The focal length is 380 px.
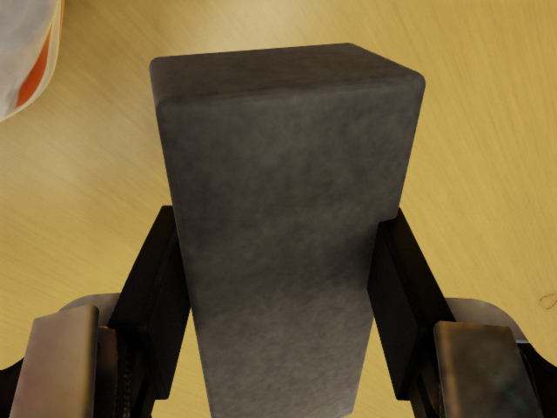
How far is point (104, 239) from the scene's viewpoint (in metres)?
0.25

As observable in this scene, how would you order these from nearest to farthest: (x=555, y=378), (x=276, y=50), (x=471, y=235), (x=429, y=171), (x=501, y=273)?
(x=555, y=378), (x=276, y=50), (x=429, y=171), (x=471, y=235), (x=501, y=273)

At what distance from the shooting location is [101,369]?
0.175 feet

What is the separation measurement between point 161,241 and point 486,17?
0.25 metres

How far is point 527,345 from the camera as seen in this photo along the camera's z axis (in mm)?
63

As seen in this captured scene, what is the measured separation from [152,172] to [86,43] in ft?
0.25

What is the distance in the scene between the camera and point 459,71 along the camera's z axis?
0.837 ft

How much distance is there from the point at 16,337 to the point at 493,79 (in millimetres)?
385

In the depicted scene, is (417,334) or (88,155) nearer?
(417,334)

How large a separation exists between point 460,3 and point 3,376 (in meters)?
0.27

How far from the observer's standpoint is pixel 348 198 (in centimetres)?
8.0

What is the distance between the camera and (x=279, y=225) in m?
0.08

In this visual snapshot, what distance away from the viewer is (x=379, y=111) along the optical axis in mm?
71

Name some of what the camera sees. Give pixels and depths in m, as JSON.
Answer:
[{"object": "dark gray eraser", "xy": [241, 131], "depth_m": 0.064}]

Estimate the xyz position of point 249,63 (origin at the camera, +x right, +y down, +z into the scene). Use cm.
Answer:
(-0.6, -2.9, 7.7)

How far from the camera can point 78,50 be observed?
18.9 cm

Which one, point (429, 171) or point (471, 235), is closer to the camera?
point (429, 171)

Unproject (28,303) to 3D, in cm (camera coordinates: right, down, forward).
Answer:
(-17.2, 6.5, 26.4)
